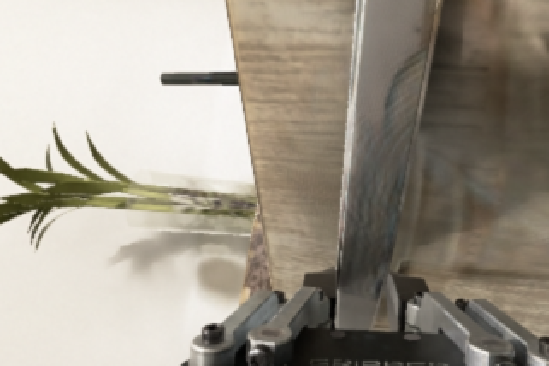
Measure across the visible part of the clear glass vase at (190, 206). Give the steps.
Real size ≈ 7.2 cm
Edge pixels: (189, 230), (193, 174)
Size in pixels = √((193 − 189)² + (230 − 174)²) = 56 px
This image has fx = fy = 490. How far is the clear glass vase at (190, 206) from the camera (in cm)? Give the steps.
Distance = focal length × real size ÷ size in pixels = 490 × 7.2 ÷ 56 = 63.0 cm
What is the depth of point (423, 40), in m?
0.13
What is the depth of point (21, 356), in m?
0.71
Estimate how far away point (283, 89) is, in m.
0.17
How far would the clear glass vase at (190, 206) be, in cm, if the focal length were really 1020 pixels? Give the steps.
Distance = focal length × real size ÷ size in pixels = 1020 × 7.2 ÷ 56 = 131.1 cm
